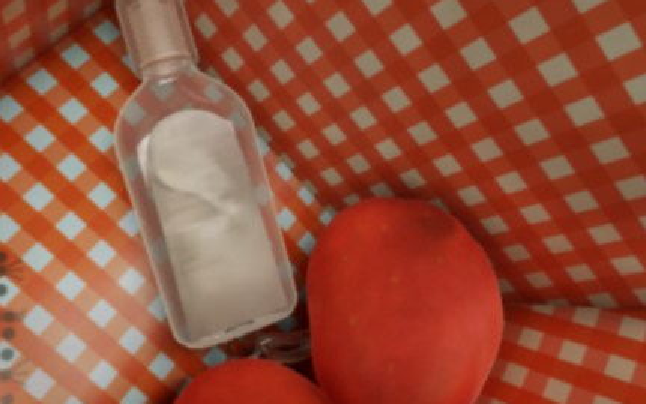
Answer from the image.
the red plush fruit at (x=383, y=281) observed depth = 116 mm.
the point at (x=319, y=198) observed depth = 158 mm.
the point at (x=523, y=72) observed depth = 110 mm.
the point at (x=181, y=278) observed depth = 116 mm.
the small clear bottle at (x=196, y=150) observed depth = 121 mm.
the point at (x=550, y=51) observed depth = 106 mm.
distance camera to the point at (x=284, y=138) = 148 mm.
